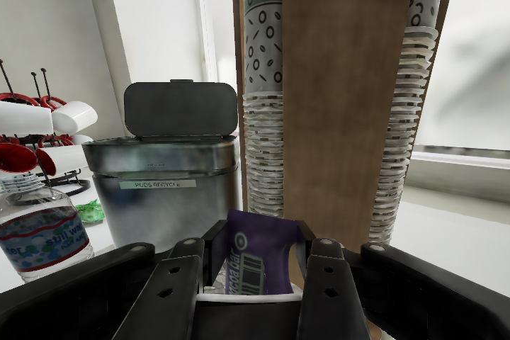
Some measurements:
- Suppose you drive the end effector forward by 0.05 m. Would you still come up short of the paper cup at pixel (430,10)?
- No
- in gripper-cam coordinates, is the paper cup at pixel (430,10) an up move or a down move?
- Up
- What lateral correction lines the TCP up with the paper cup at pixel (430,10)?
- Right 0.14 m
